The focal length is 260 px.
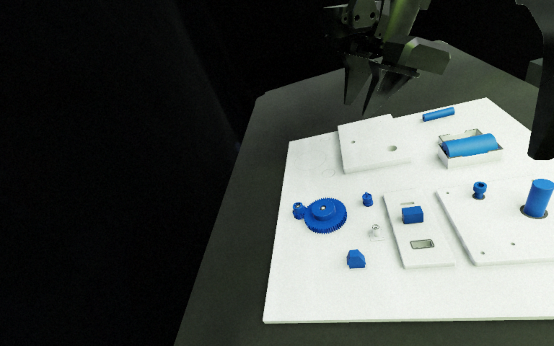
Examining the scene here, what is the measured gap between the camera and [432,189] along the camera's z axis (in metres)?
0.354

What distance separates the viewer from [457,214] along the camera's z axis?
30.4 cm

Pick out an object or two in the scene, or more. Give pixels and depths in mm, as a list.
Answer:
- large blue gear (328, 223): 355 mm
- blue rod (436, 113): 466 mm
- blue block (412, 214): 305 mm
- large blue cylinder (477, 142): 353 mm

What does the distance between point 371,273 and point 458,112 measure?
36.2cm

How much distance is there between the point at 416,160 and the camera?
0.409 meters

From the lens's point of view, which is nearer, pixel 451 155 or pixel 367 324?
pixel 367 324

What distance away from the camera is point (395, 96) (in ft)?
1.984

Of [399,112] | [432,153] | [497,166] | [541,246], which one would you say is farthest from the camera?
[399,112]

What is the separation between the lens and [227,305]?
1.066 ft

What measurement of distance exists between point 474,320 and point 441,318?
2.7 cm

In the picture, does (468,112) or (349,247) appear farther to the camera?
(468,112)

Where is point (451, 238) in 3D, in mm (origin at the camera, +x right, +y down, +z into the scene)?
(199, 75, 293)

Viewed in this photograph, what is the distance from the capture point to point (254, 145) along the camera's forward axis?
2.109 feet

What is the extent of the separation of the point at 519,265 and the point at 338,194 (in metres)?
0.216

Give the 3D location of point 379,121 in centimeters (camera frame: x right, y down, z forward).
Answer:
(20.2, -10.1, 50.6)

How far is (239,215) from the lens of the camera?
45.2 centimetres

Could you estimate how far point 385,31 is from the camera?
12.12 inches

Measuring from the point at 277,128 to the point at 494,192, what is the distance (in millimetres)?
468
